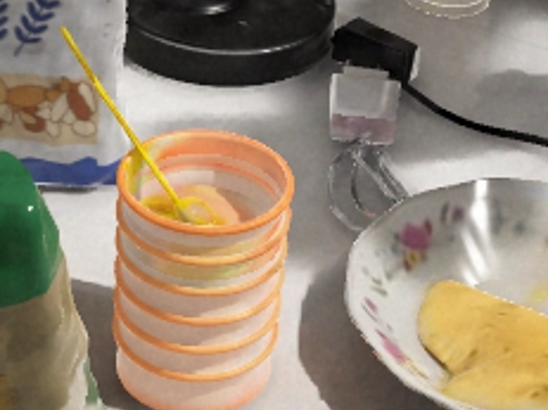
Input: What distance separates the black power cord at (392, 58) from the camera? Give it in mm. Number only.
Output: 990
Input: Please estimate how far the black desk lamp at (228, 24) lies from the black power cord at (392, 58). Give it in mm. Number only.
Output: 110
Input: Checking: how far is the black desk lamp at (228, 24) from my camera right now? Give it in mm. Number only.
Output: 996
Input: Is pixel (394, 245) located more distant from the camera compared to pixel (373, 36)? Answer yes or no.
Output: no
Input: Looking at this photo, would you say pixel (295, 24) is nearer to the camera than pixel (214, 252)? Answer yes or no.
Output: no
